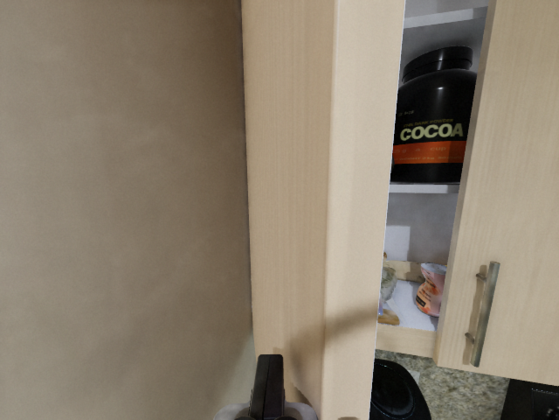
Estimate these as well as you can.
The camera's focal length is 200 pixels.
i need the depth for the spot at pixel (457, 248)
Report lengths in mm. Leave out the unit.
372
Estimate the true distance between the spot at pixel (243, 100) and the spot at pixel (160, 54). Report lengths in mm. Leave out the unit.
230
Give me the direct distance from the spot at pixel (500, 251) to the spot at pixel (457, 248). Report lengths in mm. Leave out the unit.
67
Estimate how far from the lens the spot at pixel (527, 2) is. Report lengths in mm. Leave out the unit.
295
